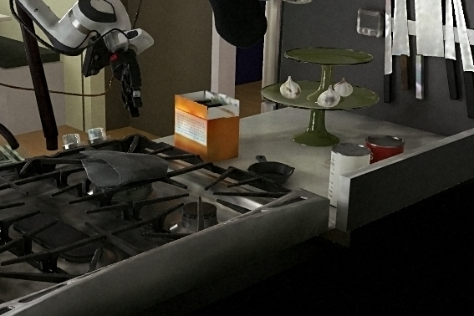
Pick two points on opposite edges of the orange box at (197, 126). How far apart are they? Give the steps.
Actual size ≈ 15.6 cm
Edge pixels: (174, 126), (239, 126)
Apparent size = 239 − 174 = 65 px
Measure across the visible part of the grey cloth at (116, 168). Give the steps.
Actual size ≈ 16.2 cm
Edge pixels: (85, 168), (167, 168)
Apparent size = 167 − 85 = 82 px
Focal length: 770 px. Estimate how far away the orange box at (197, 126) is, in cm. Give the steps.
Distance = focal length × actual size ÷ apparent size = 770 × 15.6 ÷ 65 = 184.8 cm
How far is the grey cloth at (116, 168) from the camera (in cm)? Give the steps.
Distance = focal length × actual size ÷ apparent size = 770 × 16.2 ÷ 82 = 152.1 cm
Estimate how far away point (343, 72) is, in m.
2.139
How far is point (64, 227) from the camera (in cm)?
136.8
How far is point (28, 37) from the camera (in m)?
2.086
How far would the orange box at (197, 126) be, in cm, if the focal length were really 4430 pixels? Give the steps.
Distance = focal length × actual size ÷ apparent size = 4430 × 15.6 ÷ 65 = 1063.2 cm
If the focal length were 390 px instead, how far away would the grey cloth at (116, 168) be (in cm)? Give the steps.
Distance = focal length × actual size ÷ apparent size = 390 × 16.2 ÷ 82 = 77.0 cm
